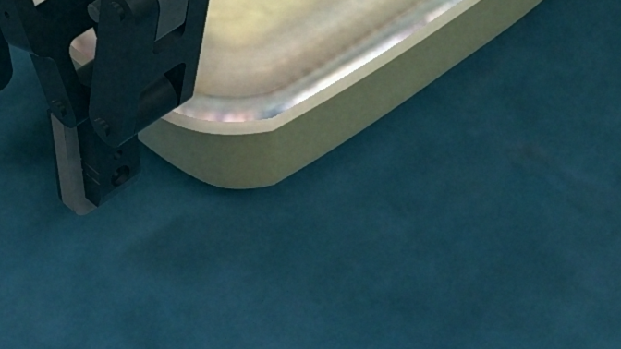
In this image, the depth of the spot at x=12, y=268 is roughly 0.663 metres.
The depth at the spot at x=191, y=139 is 0.652 metres.
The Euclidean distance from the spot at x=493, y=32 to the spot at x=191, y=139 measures 0.108 metres.
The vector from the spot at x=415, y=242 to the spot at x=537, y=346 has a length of 0.049 metres.
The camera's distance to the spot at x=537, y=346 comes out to 0.640 metres.
